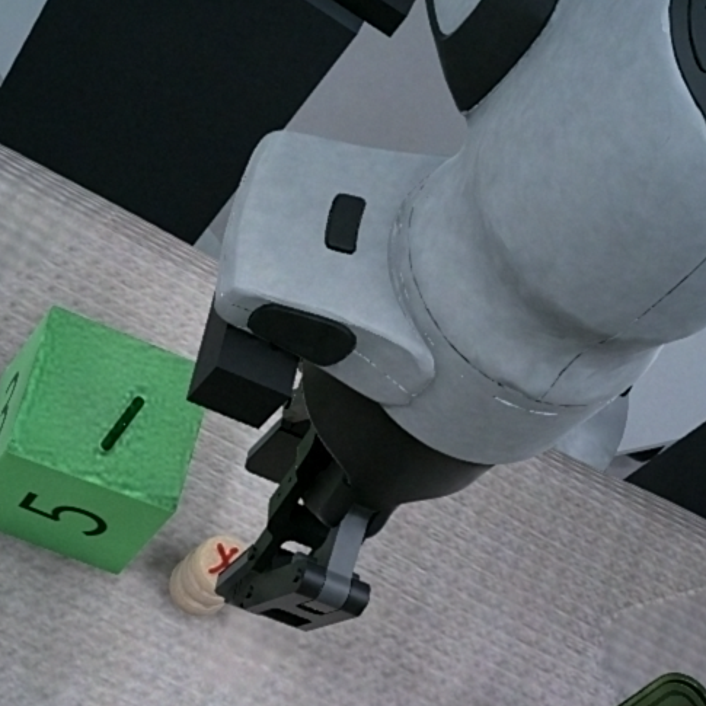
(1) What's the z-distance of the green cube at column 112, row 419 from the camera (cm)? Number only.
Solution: 78.8
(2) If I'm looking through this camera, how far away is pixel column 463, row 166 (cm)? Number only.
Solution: 59.9
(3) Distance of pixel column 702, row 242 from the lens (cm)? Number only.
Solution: 53.1
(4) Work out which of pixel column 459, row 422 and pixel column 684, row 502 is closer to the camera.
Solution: pixel column 459, row 422
